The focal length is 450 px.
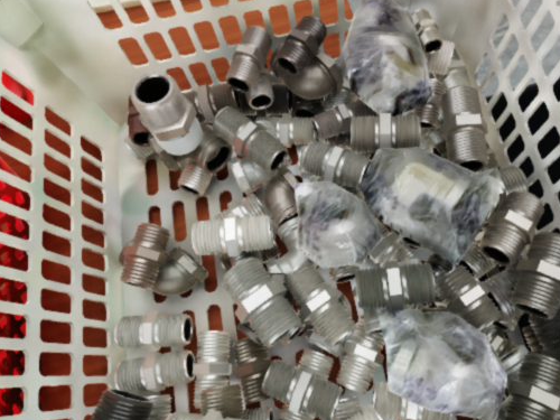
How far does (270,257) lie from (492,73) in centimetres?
18.6

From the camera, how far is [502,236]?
0.726 feet

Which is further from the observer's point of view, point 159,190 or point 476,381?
point 159,190

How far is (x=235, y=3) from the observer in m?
0.285

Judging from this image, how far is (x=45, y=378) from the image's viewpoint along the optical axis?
0.754 ft

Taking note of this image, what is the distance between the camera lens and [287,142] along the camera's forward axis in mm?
314

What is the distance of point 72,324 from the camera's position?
0.845 feet

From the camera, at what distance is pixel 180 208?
0.334 m

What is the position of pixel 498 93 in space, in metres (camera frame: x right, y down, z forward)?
(0.140, -0.074, 0.279)

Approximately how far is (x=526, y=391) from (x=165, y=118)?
22.1 cm

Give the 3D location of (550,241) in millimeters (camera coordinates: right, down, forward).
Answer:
(130, 15, 207)

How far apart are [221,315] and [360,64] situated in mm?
180

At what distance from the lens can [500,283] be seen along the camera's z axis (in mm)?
226

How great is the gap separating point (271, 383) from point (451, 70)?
23.5cm

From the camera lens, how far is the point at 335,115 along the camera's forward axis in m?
0.288

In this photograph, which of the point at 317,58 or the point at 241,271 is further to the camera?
the point at 317,58

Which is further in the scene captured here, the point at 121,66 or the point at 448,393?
the point at 121,66
